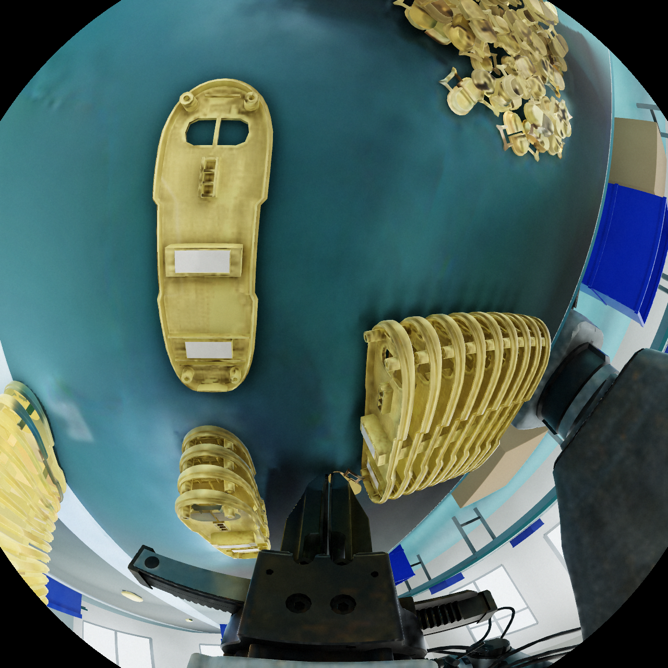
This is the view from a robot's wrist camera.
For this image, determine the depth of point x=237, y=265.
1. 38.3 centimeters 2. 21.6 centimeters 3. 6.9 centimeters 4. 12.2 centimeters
3
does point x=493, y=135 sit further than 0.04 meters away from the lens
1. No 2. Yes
2
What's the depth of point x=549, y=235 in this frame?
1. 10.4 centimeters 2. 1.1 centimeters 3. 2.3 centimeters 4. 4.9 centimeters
1
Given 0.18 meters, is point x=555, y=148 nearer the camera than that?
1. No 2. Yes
2
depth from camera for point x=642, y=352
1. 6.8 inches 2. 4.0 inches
2
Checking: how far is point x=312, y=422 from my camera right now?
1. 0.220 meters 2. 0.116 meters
2
